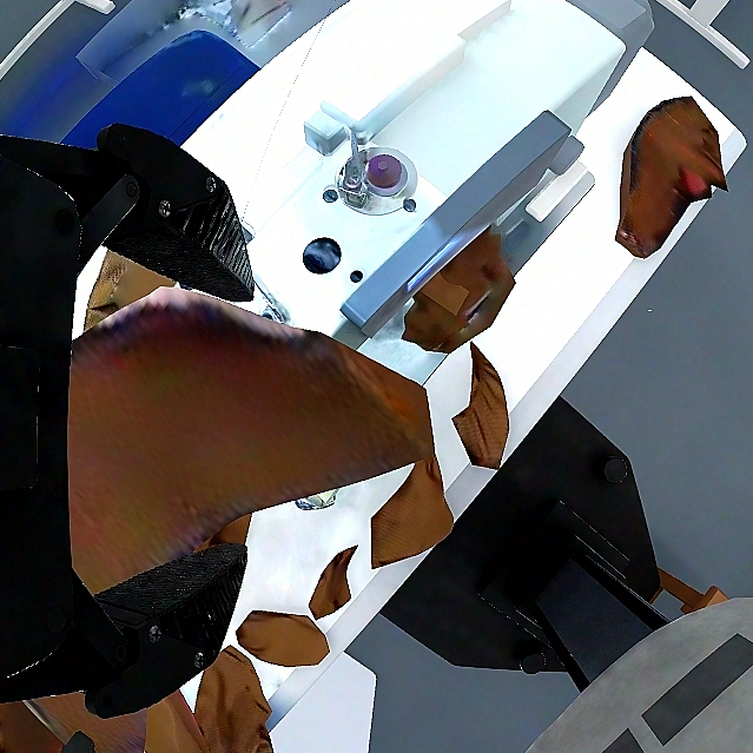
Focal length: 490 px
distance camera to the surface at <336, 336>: 277 millimetres
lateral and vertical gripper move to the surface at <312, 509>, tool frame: 86 millimetres left; 84 millimetres down
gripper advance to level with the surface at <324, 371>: 7 millimetres
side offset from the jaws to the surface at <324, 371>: 27 millimetres right
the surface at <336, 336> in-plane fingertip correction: 5 millimetres right; 52 millimetres up
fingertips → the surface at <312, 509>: 302 millimetres
